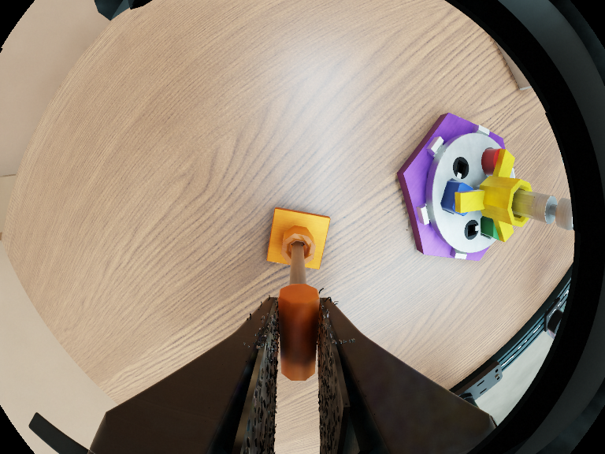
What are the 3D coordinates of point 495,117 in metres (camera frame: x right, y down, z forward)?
(0.224, -0.128, 0.197)

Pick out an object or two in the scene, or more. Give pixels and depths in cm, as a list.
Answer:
- stand [298, 221]: 21.0 cm
- yellow three-armed collar [499, 188]: 14.1 cm

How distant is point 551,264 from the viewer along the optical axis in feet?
0.813

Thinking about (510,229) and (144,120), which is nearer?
(510,229)

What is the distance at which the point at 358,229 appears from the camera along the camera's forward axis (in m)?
0.222

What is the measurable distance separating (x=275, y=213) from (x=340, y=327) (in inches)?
6.05

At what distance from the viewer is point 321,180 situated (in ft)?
0.693

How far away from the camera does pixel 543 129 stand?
19.9 cm

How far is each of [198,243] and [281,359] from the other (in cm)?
16.9

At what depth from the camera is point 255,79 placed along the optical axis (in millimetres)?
188

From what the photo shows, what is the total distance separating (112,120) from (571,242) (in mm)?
715

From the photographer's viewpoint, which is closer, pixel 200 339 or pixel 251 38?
pixel 251 38

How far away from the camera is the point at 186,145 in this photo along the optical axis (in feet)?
0.654

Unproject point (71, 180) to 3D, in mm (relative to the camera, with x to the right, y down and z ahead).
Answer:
(-287, -57, 198)

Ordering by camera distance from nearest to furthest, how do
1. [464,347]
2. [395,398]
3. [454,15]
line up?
[395,398] < [454,15] < [464,347]

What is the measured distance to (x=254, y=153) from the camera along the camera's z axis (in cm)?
20.4

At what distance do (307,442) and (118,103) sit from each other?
0.571 meters

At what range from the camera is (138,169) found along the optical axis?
0.202m
